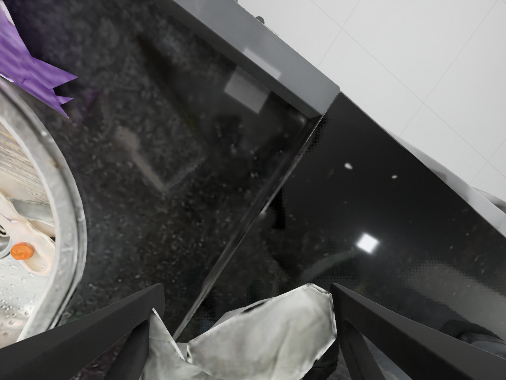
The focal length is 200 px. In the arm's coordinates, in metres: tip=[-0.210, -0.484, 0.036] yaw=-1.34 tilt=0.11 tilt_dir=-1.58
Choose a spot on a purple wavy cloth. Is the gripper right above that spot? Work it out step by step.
Purple wavy cloth: at (29, 78)
Going straight down, the gripper lands at: (242, 251)
Error right in the image ≈ -0.111 m
Error up in the image ≈ 0.105 m
Image right, in the arm's axes = (cos(yaw), sin(yaw)) = (cos(-1.34), sin(-1.34)) = (0.229, -0.973)
Image up, in the arm's axes = (-sin(yaw), cos(yaw)) = (0.973, 0.229)
Move = error right × image right + error up × image up = -0.111 × (0.229, -0.973) + 0.105 × (0.973, 0.229) = (0.077, 0.132) m
Target = tip + move = (-0.210, -0.484) + (0.077, 0.132) = (-0.133, -0.352) m
Distance to move = √(0.077² + 0.132²) = 0.153 m
Lined up (within 0.02 m)? 0.153 ≥ 0.02, so no
